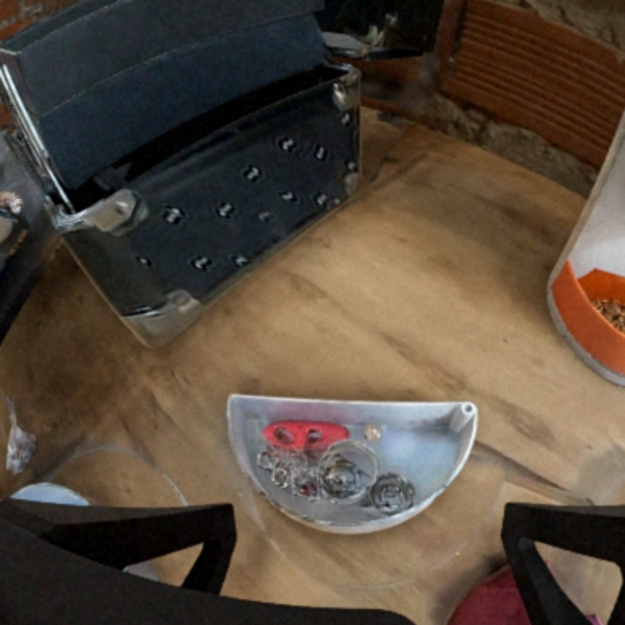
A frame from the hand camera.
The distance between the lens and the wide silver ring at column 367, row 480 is 142 millimeters.
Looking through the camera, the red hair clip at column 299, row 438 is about 152 millimeters away.
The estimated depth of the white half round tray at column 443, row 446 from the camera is 147 millimeters.
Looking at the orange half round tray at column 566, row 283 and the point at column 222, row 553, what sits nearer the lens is the point at column 222, row 553.
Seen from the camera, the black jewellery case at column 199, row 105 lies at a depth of 154 millimeters.
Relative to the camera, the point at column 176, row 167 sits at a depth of 138 millimeters.
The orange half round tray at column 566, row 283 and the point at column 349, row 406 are 130 millimeters apart.
